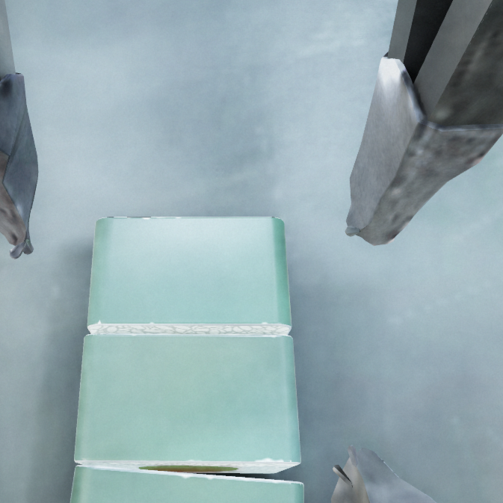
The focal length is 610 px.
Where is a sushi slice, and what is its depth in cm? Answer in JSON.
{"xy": [200, 411], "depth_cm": 10.1}
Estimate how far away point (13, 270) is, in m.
0.15
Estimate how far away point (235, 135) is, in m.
0.17
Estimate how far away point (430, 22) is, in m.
0.10
